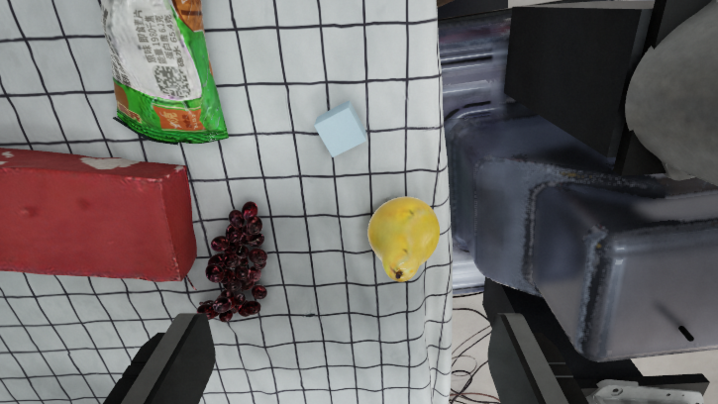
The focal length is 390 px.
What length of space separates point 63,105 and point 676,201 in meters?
0.675

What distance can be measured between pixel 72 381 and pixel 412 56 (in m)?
0.629

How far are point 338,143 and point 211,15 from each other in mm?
155

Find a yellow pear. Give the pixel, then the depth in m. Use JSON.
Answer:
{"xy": [417, 232], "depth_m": 0.370}

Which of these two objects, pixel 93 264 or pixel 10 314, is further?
pixel 10 314

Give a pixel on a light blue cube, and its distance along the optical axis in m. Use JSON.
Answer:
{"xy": [335, 126], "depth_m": 0.350}

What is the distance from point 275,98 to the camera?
1.222 ft

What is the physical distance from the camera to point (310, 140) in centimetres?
38.5

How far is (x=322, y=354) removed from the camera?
53.2 centimetres

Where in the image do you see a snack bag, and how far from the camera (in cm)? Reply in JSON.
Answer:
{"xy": [161, 20], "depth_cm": 29.9}

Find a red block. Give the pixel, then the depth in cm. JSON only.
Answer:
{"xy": [44, 201], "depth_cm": 37.3}

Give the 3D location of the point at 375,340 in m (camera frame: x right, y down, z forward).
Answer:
(0.022, 0.183, 0.515)

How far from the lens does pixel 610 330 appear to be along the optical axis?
470mm

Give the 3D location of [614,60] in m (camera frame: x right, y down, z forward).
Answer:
(0.254, -0.140, 0.380)

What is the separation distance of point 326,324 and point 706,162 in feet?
1.401

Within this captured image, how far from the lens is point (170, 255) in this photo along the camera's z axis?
403mm

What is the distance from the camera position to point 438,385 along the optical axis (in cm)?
60.2

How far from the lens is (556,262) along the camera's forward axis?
53.8 cm

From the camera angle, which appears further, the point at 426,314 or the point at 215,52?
the point at 426,314

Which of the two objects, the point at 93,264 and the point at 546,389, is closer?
the point at 546,389

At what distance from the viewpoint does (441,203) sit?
443mm
